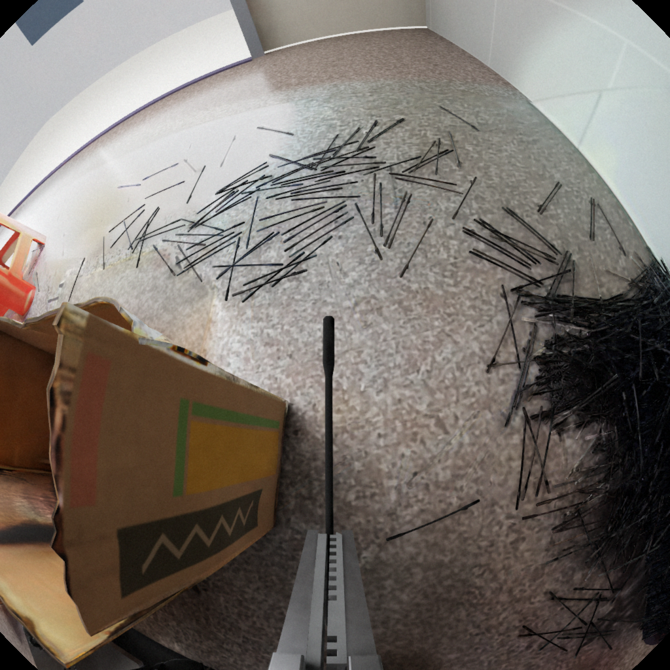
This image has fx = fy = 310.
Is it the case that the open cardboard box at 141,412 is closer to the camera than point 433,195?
Yes.
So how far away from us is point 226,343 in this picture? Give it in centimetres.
41.7 cm.
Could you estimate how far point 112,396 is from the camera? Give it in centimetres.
11.6 cm.
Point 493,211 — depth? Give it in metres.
0.421 m.
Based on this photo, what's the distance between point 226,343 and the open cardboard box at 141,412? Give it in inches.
11.3 in.
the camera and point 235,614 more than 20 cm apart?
Yes.
